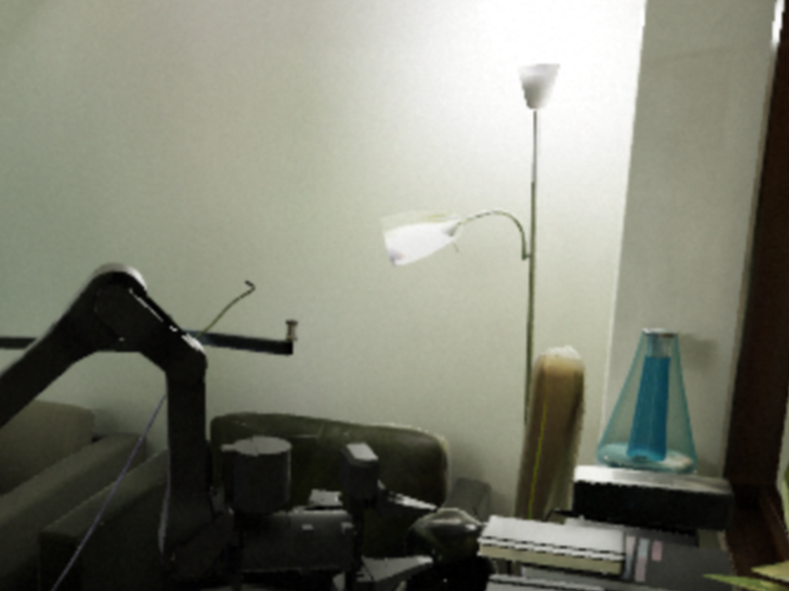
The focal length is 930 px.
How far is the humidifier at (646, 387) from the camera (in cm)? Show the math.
Real size ≈ 17.1 cm
Edges: (646, 328), (646, 469)
Apparent size = 469 - 328 = 141 px
Depth = focal length * real size / apparent size = 930 * 17.1 / 141 = 112.8 cm
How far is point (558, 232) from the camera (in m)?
2.28
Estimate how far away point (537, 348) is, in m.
2.35
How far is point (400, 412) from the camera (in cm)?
248.6
